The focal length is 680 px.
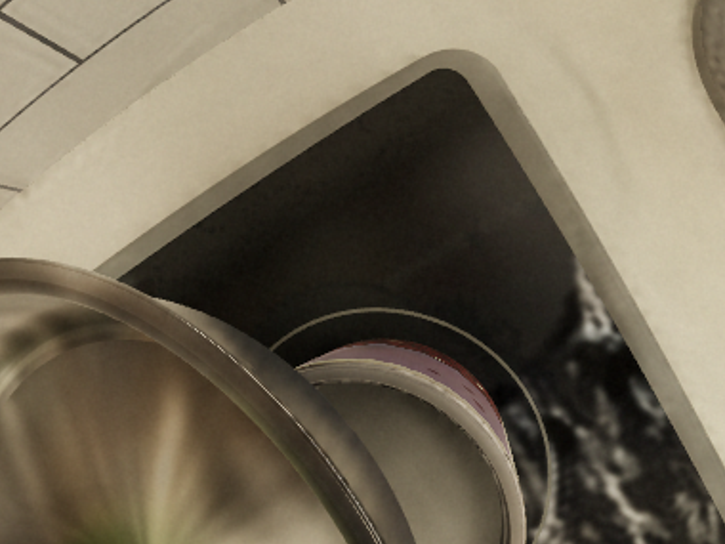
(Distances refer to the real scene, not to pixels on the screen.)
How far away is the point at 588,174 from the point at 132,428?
0.131 meters

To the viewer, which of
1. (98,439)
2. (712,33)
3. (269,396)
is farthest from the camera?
(712,33)

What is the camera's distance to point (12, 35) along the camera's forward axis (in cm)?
13.2

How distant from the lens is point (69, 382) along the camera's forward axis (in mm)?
99

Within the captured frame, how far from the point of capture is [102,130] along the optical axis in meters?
0.195

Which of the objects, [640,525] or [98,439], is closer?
[98,439]

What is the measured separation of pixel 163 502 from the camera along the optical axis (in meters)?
0.094

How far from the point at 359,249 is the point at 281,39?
0.215 ft

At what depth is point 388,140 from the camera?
0.177m

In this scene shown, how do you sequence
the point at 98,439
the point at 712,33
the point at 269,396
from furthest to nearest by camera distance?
the point at 712,33 > the point at 98,439 > the point at 269,396

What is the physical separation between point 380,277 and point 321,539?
9.5 cm

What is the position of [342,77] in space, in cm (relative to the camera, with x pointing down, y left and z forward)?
(-5.4, 0.7, 18.3)

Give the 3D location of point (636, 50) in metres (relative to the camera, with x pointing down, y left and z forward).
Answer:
(-0.063, -0.074, 0.171)

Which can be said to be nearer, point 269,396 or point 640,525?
point 269,396

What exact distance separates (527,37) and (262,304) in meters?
0.102

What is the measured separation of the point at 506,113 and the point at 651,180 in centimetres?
4.3

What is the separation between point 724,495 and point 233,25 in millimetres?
191

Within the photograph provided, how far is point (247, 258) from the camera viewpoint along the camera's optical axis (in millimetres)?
182

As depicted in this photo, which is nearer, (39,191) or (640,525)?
(640,525)

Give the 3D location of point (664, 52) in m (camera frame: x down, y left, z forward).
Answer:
(-0.063, -0.082, 0.170)

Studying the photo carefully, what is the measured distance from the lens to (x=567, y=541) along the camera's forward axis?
167mm

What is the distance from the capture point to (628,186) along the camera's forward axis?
0.171 metres

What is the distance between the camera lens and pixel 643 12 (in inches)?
6.74
